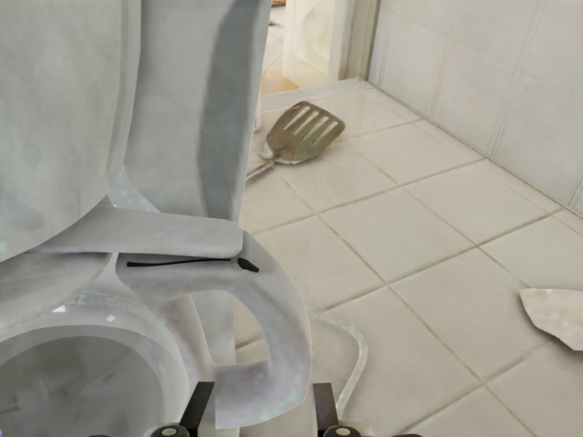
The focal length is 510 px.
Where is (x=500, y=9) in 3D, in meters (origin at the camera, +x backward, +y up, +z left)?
(-0.557, 0.227, -0.227)

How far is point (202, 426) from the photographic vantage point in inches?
6.89

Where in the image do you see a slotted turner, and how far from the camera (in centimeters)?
[299, 149], 60.2 centimeters

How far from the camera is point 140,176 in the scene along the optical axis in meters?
0.214

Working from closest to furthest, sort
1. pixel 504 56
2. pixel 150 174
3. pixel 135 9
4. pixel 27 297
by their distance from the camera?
pixel 135 9, pixel 27 297, pixel 150 174, pixel 504 56

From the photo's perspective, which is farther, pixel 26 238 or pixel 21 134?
pixel 26 238

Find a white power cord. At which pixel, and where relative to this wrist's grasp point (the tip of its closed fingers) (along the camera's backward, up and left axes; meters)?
(361, 363), offset (-0.141, -0.022, -0.058)

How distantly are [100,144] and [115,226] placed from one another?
0.049m

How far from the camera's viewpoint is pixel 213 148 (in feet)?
0.723

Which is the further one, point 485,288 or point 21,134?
point 485,288

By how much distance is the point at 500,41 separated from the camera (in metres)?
0.568

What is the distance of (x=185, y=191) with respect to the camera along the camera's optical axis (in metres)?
0.231

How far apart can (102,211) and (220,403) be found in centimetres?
11.7

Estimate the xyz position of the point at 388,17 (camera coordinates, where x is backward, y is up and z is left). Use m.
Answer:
(-0.710, 0.278, -0.134)

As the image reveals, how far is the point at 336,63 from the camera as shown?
0.820m

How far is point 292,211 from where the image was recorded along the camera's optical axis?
521 mm

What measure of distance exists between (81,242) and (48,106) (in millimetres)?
71

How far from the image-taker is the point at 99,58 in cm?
12.8

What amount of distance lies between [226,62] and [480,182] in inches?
18.03
